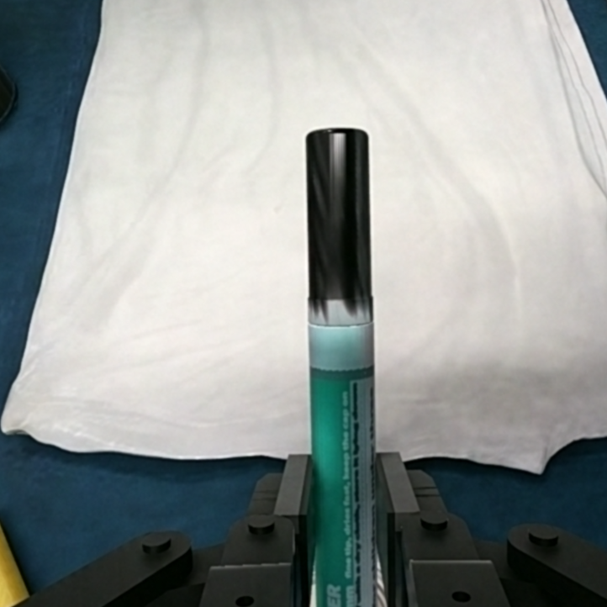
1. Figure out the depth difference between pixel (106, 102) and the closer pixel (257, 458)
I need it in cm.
12.4 centimetres
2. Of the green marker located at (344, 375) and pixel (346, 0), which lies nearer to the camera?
the green marker located at (344, 375)
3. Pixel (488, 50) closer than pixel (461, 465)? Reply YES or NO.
NO
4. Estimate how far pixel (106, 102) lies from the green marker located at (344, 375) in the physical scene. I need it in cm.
38.4 centimetres
